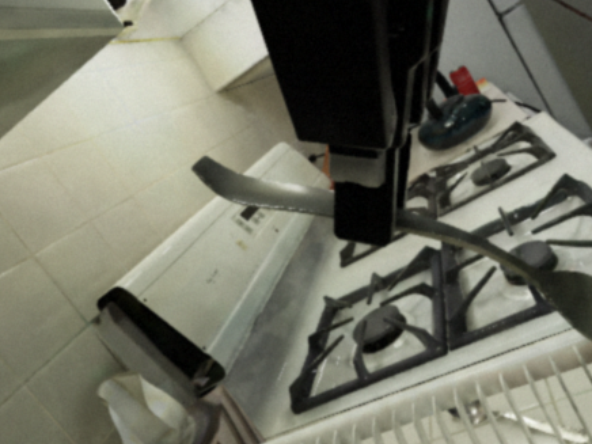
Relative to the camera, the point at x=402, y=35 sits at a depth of 132 mm.
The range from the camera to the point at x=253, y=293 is 713 mm.
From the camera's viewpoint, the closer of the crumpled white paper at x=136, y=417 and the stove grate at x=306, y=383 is the crumpled white paper.
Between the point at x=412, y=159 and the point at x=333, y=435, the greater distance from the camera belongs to the point at x=412, y=159.
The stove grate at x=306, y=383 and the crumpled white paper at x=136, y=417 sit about 271 mm from each other.
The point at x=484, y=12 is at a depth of 1663 mm.
